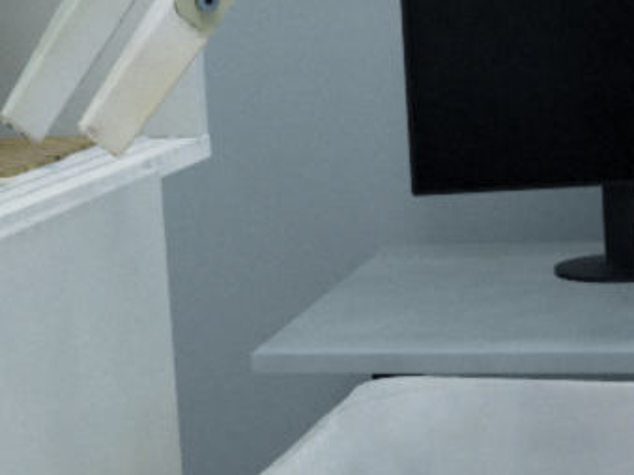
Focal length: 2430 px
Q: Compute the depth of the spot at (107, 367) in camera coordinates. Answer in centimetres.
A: approx. 104.0 cm
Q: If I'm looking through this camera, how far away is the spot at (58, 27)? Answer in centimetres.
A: approx. 86.8 cm
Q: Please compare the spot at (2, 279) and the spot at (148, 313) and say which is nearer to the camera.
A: the spot at (2, 279)
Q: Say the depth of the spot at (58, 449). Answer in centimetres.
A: approx. 98.1 cm
